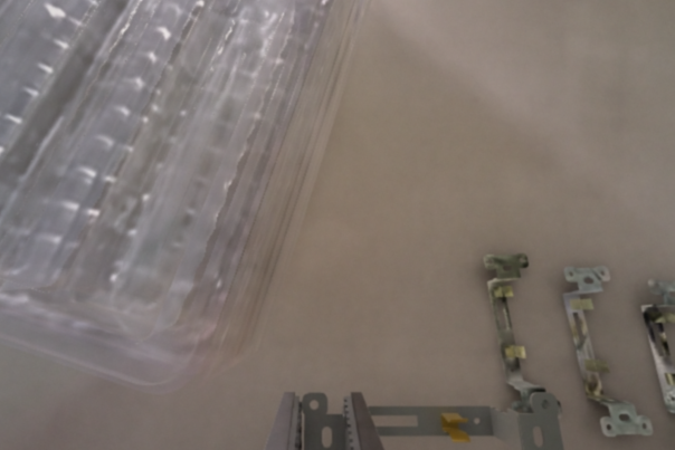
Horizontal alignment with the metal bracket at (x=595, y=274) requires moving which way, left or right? Right.
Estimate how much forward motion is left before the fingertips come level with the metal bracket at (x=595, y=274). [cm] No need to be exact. 10 cm.
